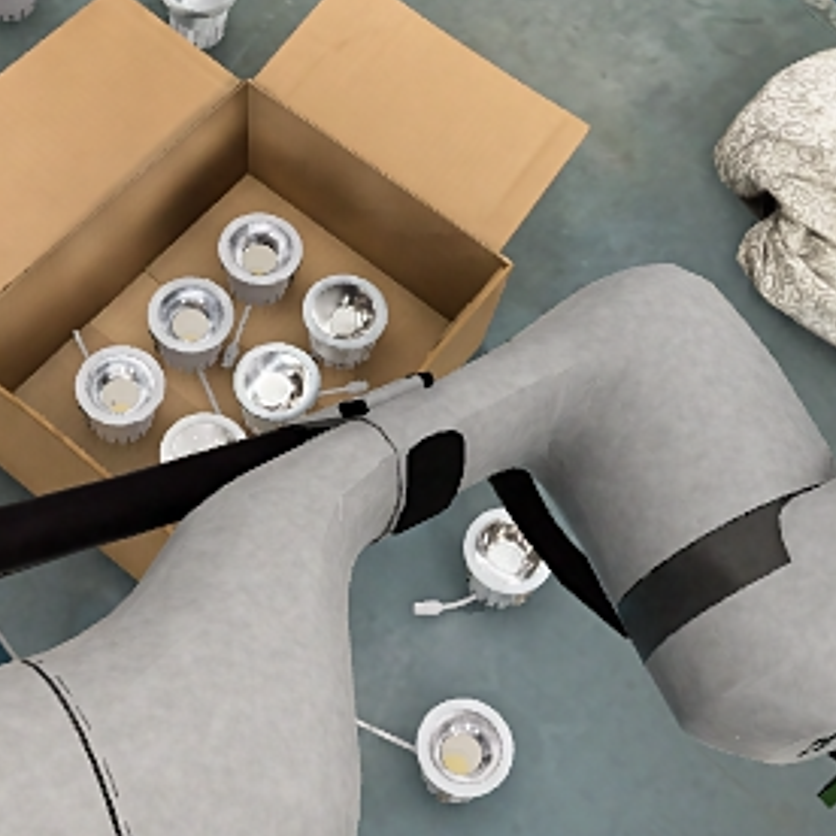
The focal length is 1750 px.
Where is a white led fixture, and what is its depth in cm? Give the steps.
Pixel: (116, 383)
Edge pixels: (117, 345), (122, 444)
Size in pixels = sqrt((122 - 117)^2 + (444 - 345)^2) = 99 px
Real size: about 7.4 cm
Distance from the camera = focal length * real size / size in pixels = 1750 * 7.4 / 99 = 130.8 cm
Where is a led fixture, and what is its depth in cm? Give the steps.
Pixel: (340, 316)
Edge pixels: (345, 275), (345, 365)
Size in pixels = 365 - 275 = 90 px
Real size: about 7.0 cm
Distance from the camera = focal length * real size / size in pixels = 1750 * 7.0 / 90 = 136.1 cm
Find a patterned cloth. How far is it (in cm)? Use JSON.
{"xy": [828, 237], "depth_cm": 143.8}
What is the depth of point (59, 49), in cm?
135.6
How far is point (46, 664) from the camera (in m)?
0.486
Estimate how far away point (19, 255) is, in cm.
125.8
